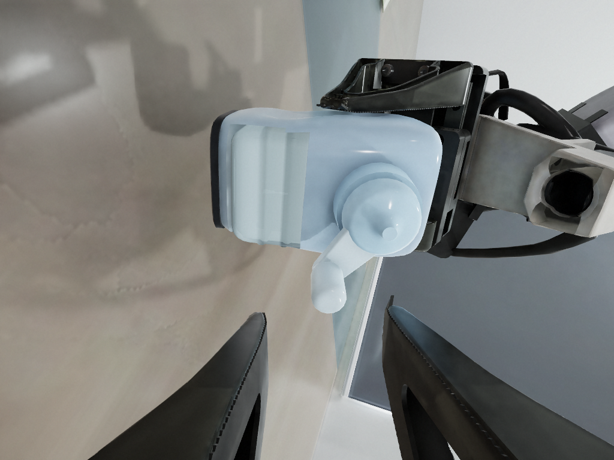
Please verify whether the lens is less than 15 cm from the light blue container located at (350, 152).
Yes
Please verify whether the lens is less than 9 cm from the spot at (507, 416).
Yes
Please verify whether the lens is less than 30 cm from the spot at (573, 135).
Yes
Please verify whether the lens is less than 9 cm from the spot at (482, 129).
No
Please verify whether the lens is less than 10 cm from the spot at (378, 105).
No
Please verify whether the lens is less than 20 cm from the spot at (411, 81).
Yes
